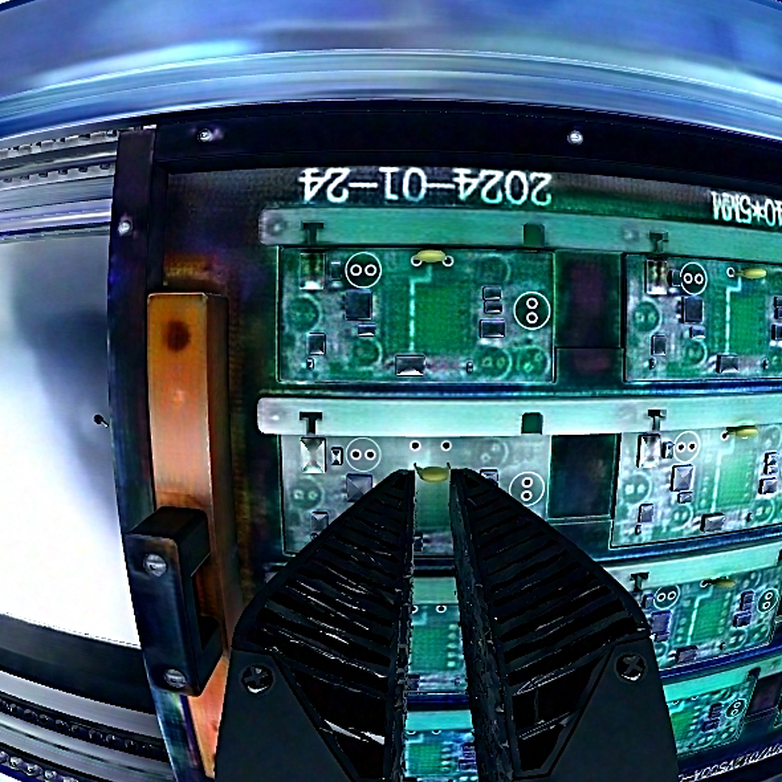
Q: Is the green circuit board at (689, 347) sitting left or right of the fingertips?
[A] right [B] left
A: A
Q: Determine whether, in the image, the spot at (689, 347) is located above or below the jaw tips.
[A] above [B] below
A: A
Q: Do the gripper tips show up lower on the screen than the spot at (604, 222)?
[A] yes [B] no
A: A
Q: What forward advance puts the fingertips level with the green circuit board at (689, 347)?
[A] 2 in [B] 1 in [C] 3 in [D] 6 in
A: B
